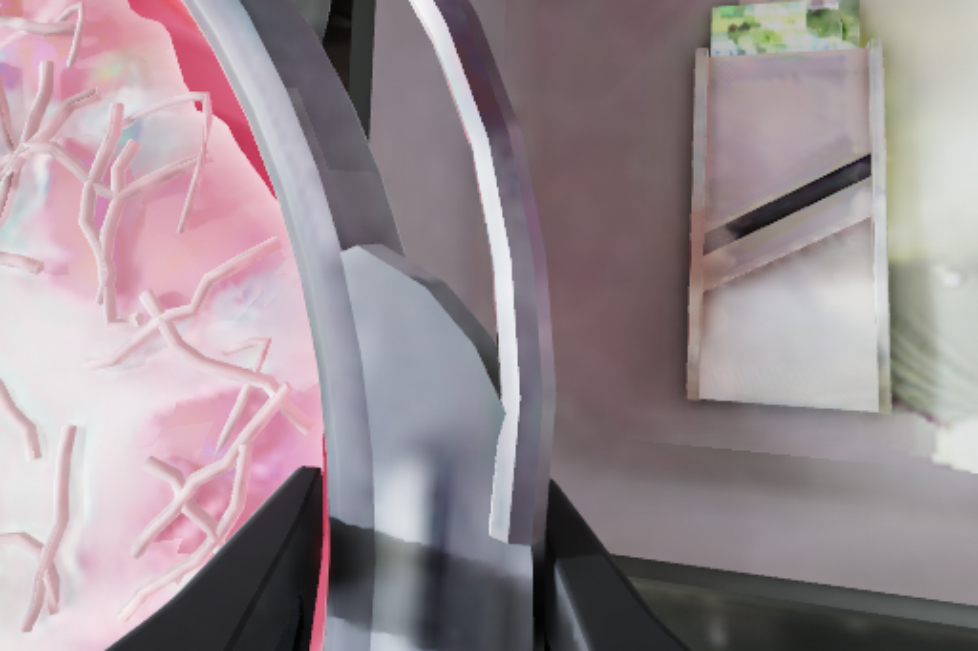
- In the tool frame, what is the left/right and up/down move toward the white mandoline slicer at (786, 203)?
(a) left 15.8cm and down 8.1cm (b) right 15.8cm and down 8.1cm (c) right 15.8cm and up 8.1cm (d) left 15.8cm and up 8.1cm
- b
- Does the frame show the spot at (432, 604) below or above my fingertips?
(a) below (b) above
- a
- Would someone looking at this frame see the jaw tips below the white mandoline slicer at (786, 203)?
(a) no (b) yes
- b
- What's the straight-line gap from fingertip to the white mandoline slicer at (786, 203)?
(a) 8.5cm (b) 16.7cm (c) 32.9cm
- c
